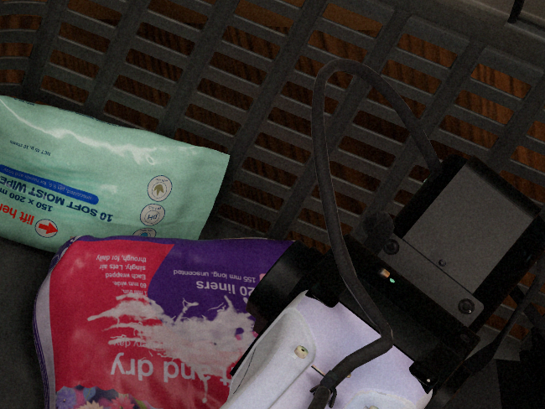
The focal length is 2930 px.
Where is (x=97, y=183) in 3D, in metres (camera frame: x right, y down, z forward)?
(-0.084, -0.010, 1.405)

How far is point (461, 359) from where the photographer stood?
3.655 feet

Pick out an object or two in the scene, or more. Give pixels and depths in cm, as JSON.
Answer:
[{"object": "light blue packet", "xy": [148, 183], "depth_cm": 140.4}]

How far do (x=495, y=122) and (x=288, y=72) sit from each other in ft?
0.320

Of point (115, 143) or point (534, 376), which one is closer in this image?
point (534, 376)

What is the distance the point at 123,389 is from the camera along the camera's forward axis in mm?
1367

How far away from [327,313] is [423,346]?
4.7cm

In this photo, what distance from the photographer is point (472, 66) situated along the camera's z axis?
1.300 m

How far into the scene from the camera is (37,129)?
1.392m

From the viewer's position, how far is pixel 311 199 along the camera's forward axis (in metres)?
1.419

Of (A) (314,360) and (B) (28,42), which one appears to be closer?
(A) (314,360)

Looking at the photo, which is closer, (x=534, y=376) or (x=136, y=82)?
(x=534, y=376)

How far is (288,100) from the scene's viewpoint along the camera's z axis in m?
1.359

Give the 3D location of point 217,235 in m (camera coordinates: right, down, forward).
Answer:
(-0.027, 0.015, 1.462)

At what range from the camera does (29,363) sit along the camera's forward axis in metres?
1.415

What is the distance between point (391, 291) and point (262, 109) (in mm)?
262

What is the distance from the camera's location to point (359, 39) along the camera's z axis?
1307 millimetres

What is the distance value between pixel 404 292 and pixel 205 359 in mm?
269
